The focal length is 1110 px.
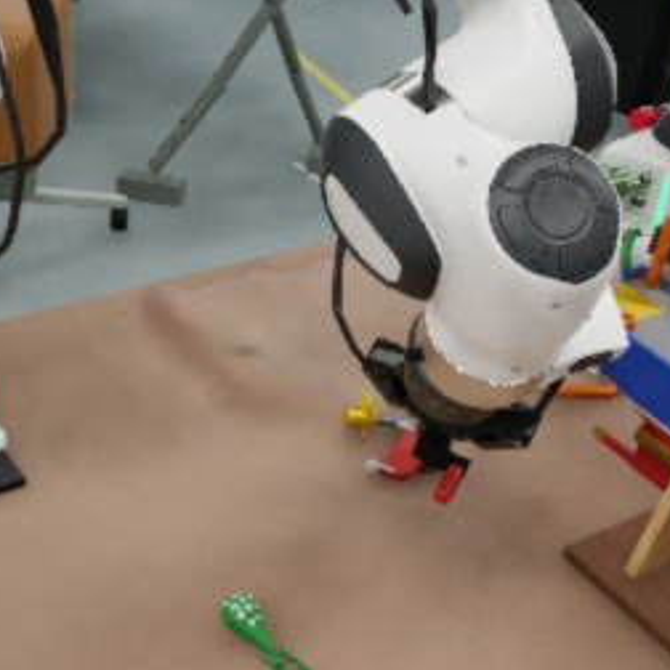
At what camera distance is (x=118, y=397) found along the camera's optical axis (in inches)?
42.27

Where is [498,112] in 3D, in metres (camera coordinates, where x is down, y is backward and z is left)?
(-0.117, -0.610, -0.087)

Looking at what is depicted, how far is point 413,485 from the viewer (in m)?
1.02

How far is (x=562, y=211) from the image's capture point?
0.55 metres

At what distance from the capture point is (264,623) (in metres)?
0.82

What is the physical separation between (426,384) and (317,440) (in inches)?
14.28

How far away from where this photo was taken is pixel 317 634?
0.84m

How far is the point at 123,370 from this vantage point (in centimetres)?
111.2

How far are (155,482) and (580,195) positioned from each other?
54.0cm

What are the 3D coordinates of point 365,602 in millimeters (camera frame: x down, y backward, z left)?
(216, -881, -25)

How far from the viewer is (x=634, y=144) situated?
1457 mm

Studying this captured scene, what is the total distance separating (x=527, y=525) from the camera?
0.99 m

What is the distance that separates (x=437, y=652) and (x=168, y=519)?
25.6 cm
